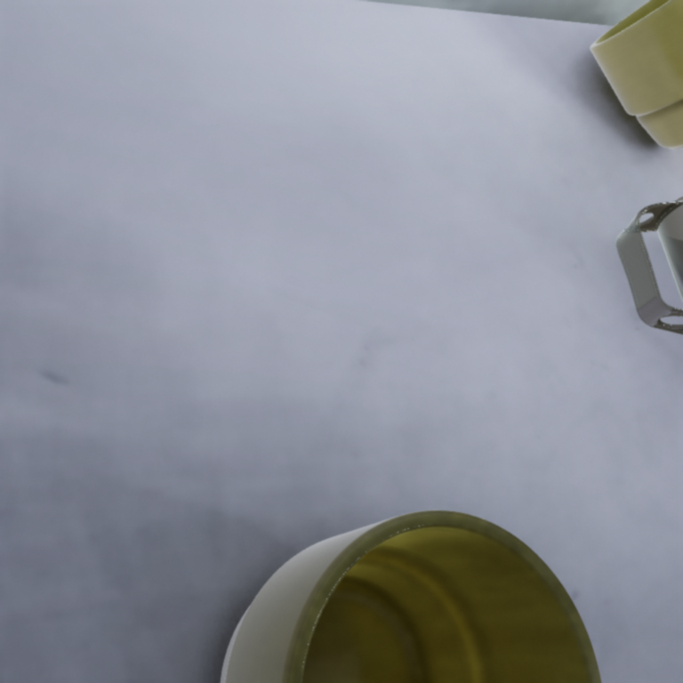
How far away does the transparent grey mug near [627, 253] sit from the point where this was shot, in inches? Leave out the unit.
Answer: 13.7
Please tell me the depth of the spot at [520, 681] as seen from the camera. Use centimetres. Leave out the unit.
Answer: 18.9
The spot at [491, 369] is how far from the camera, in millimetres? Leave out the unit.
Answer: 291
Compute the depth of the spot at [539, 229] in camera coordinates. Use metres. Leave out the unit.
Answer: 0.338
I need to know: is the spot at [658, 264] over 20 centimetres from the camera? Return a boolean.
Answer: true
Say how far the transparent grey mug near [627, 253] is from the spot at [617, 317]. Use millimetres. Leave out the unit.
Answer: 35
